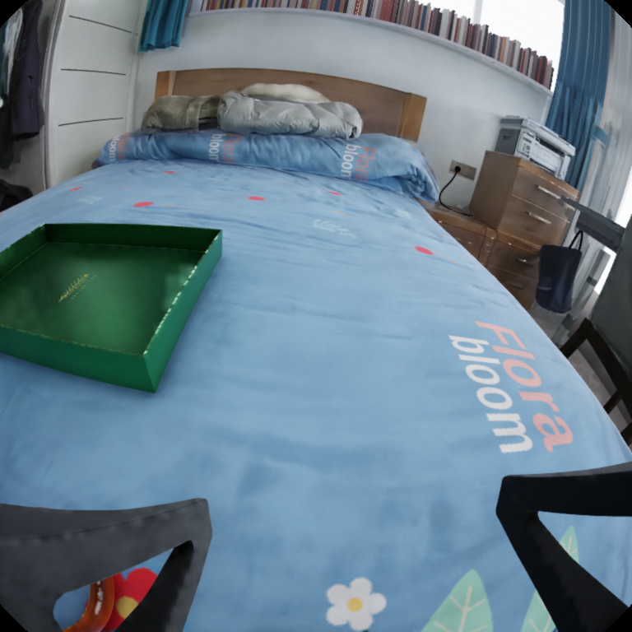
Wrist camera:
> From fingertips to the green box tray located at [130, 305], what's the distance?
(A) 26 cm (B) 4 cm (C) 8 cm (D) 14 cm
(A) 26 cm
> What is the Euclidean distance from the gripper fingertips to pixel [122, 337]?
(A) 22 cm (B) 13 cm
(A) 22 cm
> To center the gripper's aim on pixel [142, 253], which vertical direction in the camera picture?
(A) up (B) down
(A) up
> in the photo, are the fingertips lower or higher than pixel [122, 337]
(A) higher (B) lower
(B) lower
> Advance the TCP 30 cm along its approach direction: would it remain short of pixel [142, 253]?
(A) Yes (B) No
(B) No
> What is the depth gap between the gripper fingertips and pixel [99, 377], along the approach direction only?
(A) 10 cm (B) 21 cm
(A) 10 cm
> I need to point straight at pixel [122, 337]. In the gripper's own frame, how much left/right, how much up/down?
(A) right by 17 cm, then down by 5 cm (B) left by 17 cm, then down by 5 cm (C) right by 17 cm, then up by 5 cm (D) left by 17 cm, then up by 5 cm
(D) left by 17 cm, then up by 5 cm
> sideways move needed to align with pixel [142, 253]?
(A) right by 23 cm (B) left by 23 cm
(B) left by 23 cm
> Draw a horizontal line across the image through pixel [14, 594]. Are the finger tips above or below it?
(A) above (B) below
(A) above
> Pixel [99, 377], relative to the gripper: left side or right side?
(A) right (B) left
(B) left
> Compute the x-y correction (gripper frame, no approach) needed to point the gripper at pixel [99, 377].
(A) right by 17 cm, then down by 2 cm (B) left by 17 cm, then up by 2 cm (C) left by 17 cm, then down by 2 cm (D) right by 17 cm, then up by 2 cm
(B) left by 17 cm, then up by 2 cm
